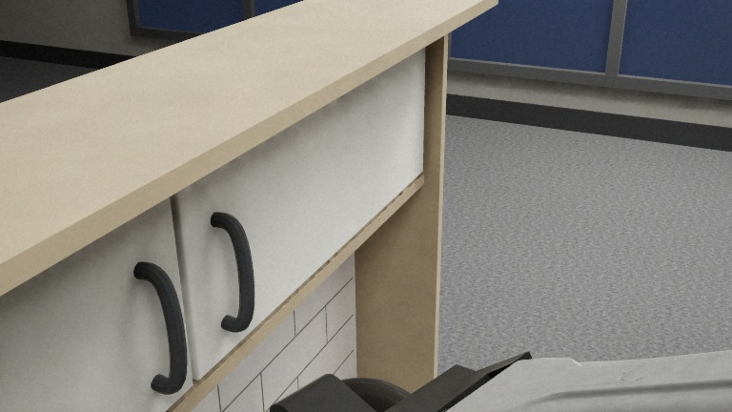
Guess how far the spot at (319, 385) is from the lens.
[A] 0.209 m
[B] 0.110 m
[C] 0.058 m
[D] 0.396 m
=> [D] 0.396 m
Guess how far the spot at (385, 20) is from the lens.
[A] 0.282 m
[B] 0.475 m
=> [B] 0.475 m
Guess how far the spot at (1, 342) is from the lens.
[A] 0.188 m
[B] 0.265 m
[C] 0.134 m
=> [B] 0.265 m
